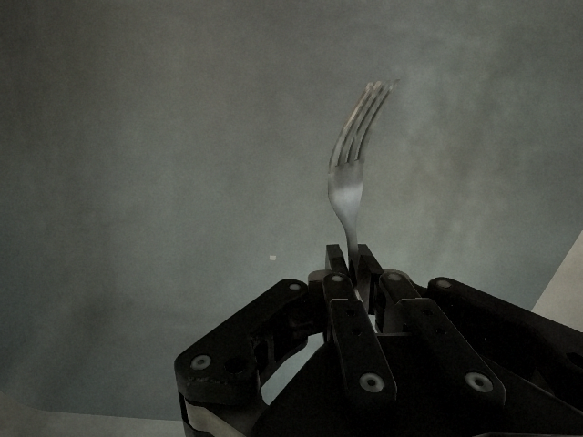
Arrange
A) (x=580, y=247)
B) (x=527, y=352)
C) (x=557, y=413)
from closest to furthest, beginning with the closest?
(x=557, y=413)
(x=527, y=352)
(x=580, y=247)

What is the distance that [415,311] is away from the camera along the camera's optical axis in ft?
0.320

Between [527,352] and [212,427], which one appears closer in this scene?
[212,427]

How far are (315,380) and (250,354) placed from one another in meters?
0.019

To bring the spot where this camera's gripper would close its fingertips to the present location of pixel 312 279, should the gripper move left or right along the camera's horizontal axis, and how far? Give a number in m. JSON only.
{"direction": "left", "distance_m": 0.021}

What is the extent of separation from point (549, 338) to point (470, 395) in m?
0.044

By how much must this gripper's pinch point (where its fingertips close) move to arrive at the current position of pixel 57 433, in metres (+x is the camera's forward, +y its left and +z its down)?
(0.011, 0.174, 0.108)

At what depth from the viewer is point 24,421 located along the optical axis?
0.184 m

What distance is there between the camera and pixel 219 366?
3.18 inches

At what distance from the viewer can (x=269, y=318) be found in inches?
4.04

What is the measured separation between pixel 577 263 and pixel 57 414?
0.317 metres

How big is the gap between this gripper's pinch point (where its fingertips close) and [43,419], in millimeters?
213

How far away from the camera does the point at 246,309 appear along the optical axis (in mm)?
106

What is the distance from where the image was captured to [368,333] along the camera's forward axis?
0.087 metres

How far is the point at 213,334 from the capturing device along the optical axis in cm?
9.3

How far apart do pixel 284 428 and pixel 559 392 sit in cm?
7.7

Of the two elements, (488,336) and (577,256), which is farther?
(577,256)

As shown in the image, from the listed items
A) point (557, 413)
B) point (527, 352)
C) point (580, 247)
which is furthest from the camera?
point (580, 247)

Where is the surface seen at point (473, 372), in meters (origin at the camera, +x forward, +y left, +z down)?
(0.074, -0.045, 0.038)

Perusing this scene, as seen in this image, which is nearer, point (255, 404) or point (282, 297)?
point (255, 404)

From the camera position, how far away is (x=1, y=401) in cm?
18.0

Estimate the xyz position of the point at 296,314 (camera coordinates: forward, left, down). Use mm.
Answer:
(118, -2, 38)

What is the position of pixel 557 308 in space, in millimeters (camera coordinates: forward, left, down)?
(163, -145, 49)

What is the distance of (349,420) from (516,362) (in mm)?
77

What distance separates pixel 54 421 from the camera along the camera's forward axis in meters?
0.188

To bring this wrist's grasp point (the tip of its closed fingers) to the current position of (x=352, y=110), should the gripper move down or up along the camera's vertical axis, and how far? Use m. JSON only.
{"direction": "up", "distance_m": 0.067}

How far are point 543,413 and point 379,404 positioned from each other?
1.61 inches
